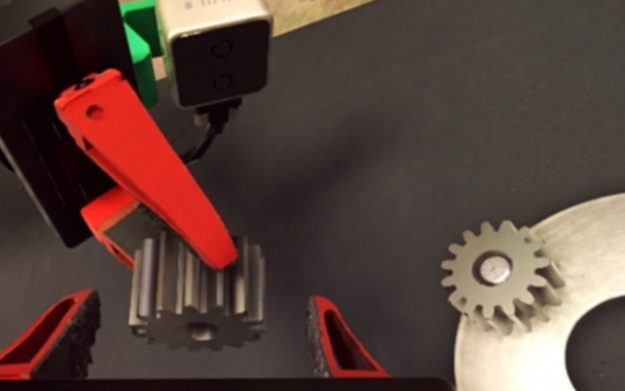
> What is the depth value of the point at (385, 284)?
roughly 30 cm
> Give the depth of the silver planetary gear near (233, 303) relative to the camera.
roughly 16 cm
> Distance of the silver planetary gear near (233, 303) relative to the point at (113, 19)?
roughly 10 cm
